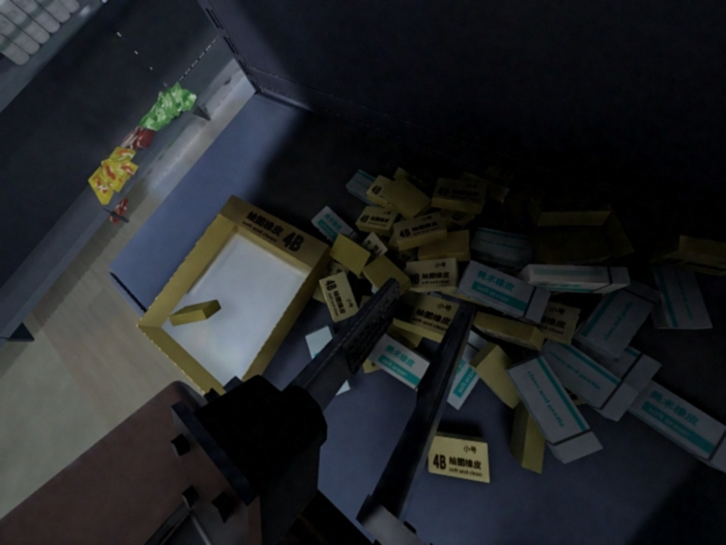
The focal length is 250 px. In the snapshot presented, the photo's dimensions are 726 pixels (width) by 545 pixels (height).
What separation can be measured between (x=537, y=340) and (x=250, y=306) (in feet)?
0.76

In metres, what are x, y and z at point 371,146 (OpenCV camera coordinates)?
(0.009, -0.135, 0.267)

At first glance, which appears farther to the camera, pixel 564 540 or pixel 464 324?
pixel 564 540

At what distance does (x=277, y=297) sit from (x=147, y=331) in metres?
0.12

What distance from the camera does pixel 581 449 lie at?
13.4cm

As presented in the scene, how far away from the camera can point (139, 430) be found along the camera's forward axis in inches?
3.28

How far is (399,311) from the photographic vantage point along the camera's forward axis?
0.483 feet

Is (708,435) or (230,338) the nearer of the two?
(708,435)

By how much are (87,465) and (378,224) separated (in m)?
0.20

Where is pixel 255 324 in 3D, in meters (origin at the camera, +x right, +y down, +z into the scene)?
(-0.100, 0.048, 0.234)

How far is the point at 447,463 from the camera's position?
0.537ft

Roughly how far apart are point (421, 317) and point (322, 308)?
110 millimetres

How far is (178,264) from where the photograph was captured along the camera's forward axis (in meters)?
0.28

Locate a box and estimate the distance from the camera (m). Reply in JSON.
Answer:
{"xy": [566, 243], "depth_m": 0.157}

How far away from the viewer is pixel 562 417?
0.14 m

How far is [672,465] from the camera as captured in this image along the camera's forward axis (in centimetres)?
14.8

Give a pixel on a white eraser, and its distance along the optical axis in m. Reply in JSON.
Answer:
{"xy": [566, 362], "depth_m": 0.156}

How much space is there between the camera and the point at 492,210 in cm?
21.7

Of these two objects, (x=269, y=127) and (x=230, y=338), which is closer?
(x=230, y=338)
